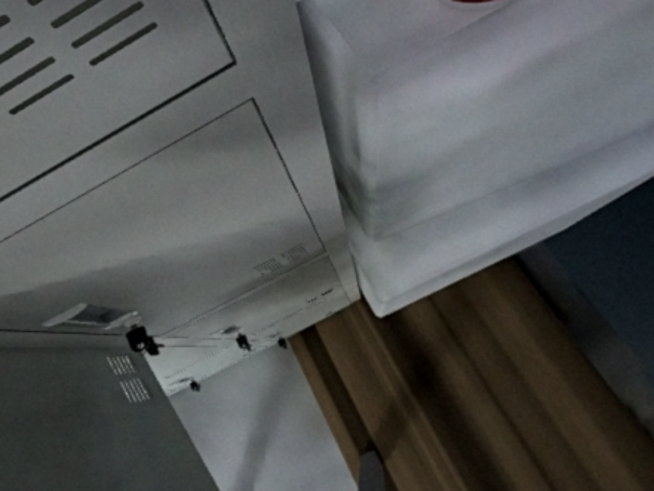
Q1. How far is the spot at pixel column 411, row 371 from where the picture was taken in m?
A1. 1.41m.

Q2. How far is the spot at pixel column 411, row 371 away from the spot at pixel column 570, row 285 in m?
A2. 0.44m.

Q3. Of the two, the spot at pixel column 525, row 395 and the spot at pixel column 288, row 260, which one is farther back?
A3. The spot at pixel column 525, row 395.

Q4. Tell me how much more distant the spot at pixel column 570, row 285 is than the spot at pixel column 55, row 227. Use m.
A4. 1.06m.

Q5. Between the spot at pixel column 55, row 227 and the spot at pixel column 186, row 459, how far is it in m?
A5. 0.41m.

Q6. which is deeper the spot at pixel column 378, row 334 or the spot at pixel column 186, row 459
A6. The spot at pixel column 378, row 334.

